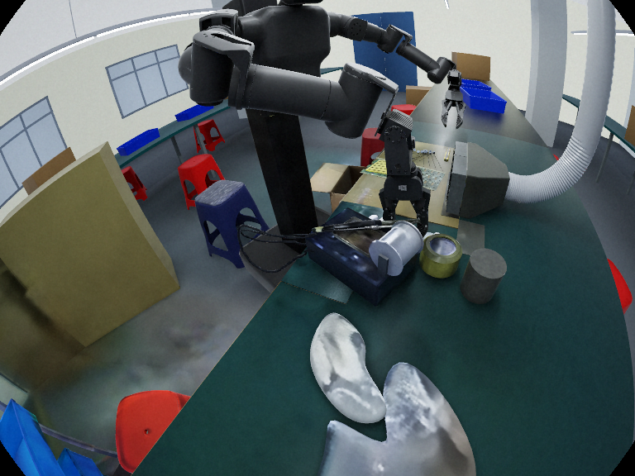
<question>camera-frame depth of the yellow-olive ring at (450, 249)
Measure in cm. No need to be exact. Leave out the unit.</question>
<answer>49</answer>
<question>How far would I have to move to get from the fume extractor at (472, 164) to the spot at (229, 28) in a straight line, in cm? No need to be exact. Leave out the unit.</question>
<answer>71</answer>
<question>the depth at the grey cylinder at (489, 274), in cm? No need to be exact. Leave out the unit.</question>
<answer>39</answer>
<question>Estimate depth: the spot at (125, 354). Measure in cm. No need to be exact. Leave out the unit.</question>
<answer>122</answer>
